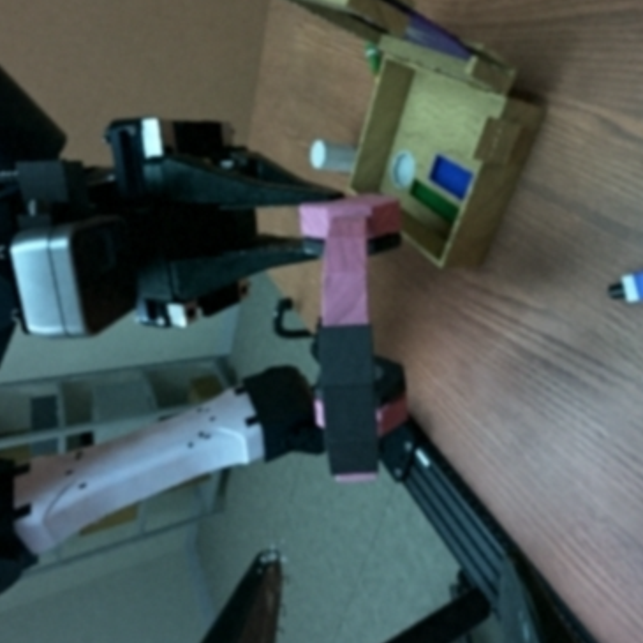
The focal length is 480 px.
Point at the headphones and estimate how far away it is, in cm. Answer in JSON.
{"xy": [344, 402], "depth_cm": 14.3}
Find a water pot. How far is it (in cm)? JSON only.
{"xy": [342, 154], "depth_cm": 61.0}
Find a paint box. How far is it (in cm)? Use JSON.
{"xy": [446, 194], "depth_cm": 48.3}
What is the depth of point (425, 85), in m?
0.507
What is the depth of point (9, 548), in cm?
37.1
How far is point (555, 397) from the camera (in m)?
0.399
